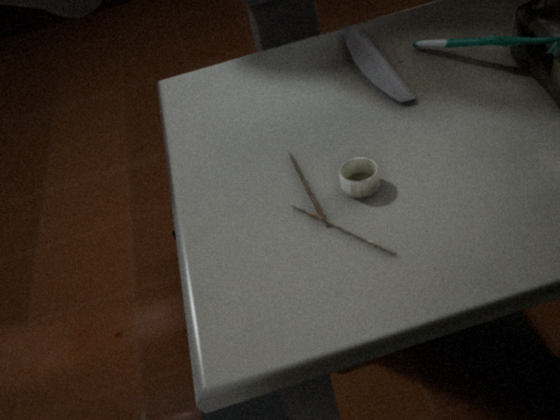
Depth reading at point (467,136)?
(A) 22.6 cm (B) 47.3 cm (C) 99.0 cm
B
From where this photo was taken, how far away is the white bottle cap at pixel (367,174)?
(A) 45.8 cm (B) 29.5 cm (C) 12.2 cm (D) 19.0 cm
A
Tell me how far into the scene the wooden stick at pixel (314,202) sits, measured from the camera.
(A) 21.4 cm (B) 44.0 cm
B
If I'm looking through this camera, how far away is the grey nail file at pixel (392,89)?
(A) 53.9 cm (B) 30.8 cm (C) 94.4 cm (D) 17.6 cm
A
Could you estimate how far point (372,274) is from the camera?
(A) 61.9 cm (B) 38.3 cm (C) 161.5 cm (D) 100.0 cm
B
Point (473,57) nearer to the lens than point (268,350)?
(A) No (B) Yes
A
What's the depth to point (265,118)?
(A) 55.3 cm (B) 30.5 cm (C) 100.5 cm (D) 182.4 cm
A
Would point (416,70) be more than 100 cm from the camera in this shot?
(A) No (B) Yes
A
